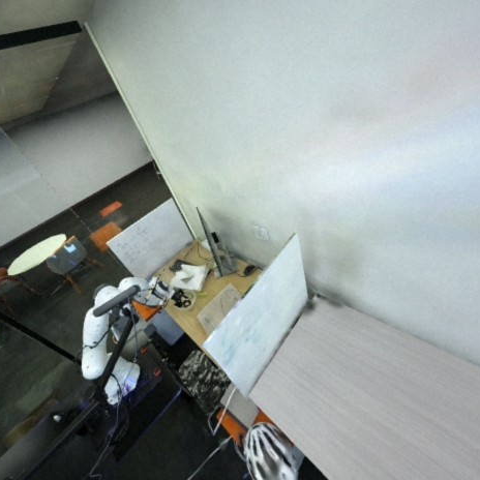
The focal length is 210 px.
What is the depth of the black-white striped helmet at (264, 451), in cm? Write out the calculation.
Physical span ≈ 23.0 cm
Opposite edges: (244, 451), (293, 451)
Span in pixels = 293 - 244 = 49 px
Depth = focal length * physical span / span in pixels = 210 * 23.0 / 49 = 98.6 cm
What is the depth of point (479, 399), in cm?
85.9
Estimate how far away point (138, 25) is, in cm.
114.9
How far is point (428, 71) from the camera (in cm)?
54.8
